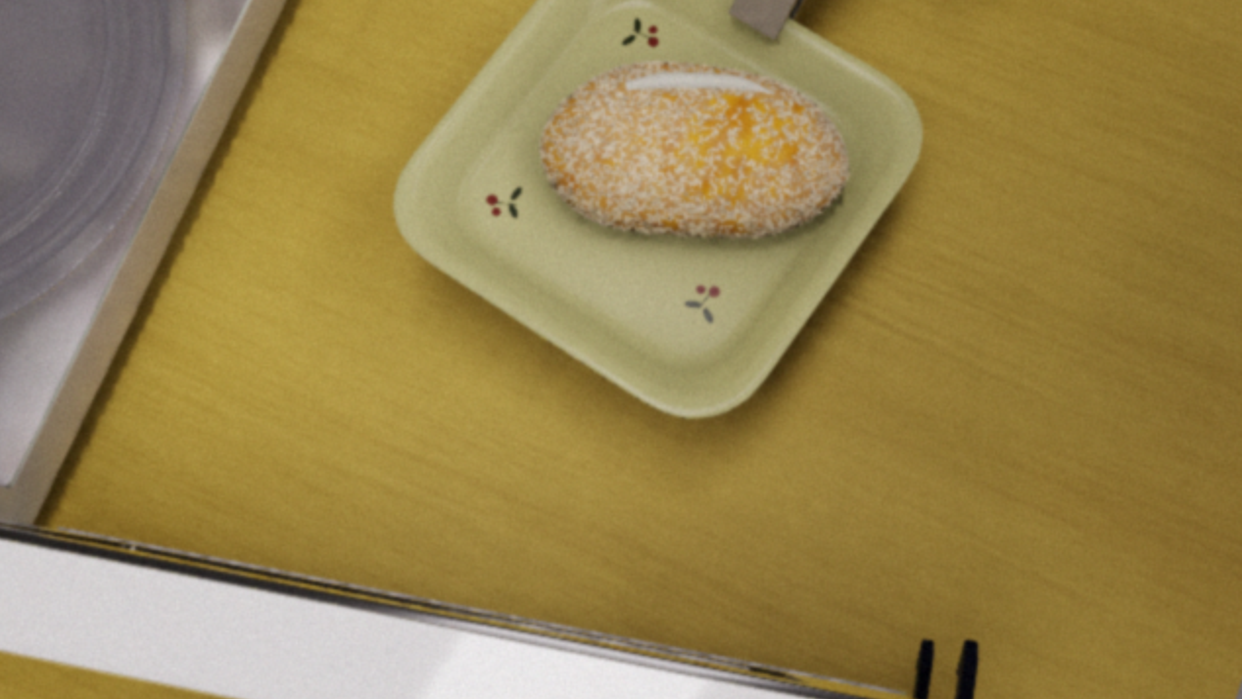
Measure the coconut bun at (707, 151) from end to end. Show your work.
Actual span ≈ 11.1 cm
Opposite edges: (540, 137), (849, 163)
Apparent span = √((849 - 540)² + (163 - 137)²) = 310 px
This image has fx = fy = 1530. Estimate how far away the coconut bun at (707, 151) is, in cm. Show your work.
Distance = focal length · actual span / apparent span = 1530 · 11.1 / 310 = 54.8 cm
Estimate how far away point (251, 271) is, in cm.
64.5
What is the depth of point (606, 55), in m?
0.592
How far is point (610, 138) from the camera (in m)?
0.540
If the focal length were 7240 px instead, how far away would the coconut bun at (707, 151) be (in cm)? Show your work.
Distance = focal length · actual span / apparent span = 7240 · 11.1 / 310 = 259.2 cm
